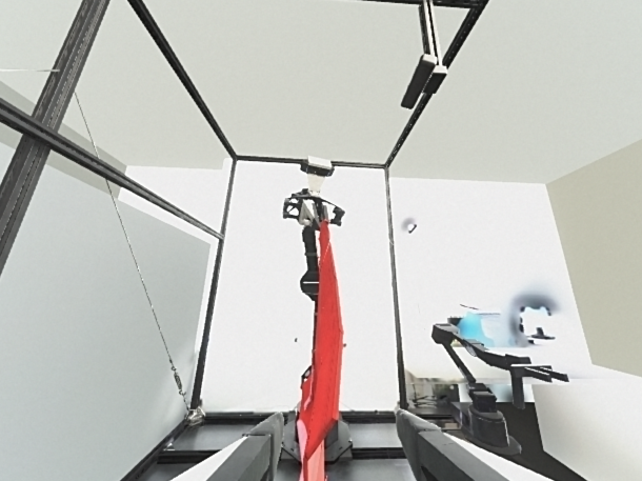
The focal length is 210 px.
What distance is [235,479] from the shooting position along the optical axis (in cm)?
6.3

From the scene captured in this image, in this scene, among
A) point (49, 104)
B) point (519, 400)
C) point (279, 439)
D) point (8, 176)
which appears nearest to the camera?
point (279, 439)

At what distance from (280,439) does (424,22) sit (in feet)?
2.15

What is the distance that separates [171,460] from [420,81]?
3.417ft

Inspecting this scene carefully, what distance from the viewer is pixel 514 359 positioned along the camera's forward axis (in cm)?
55.0

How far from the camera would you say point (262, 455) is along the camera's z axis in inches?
3.24

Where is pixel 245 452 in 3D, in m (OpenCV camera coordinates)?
(-0.027, 0.077, 0.078)

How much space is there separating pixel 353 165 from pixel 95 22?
2.684 feet

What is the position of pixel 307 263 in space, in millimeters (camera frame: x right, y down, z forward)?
(-41, 71, 668)

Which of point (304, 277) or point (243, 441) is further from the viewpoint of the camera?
point (304, 277)

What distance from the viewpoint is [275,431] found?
0.10m

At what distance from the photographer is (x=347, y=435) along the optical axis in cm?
62.4

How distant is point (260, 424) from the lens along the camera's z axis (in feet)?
0.33

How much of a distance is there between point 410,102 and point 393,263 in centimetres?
60.4

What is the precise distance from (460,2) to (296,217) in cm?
56.2

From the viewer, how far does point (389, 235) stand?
0.90 metres

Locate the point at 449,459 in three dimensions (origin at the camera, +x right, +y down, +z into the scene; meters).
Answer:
(0.044, 0.074, 0.071)

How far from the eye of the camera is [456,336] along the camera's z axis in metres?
0.79

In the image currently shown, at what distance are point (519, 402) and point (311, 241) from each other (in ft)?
2.31

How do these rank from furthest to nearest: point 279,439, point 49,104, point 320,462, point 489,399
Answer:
1. point 489,399
2. point 49,104
3. point 320,462
4. point 279,439

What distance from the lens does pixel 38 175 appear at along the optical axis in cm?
31.3

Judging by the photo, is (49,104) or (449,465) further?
(49,104)

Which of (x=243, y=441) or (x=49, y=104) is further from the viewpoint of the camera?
(x=49, y=104)
